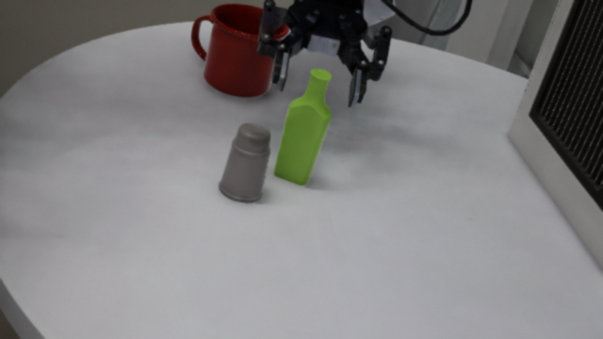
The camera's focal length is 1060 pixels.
In the real world, how wide is the toy pepper shaker? I need it in cm. Tell me briefly.
Answer:
It measures about 3.9 cm.
How long is the toy pepper shaker at its longest point? I need it in cm. Tell me briefly.
Answer:
About 7.8 cm, I think.
Which lies at the greater depth: the toy pepper shaker or the red cup at x=225, y=58? Tell me briefly.
Answer:
It's the red cup.
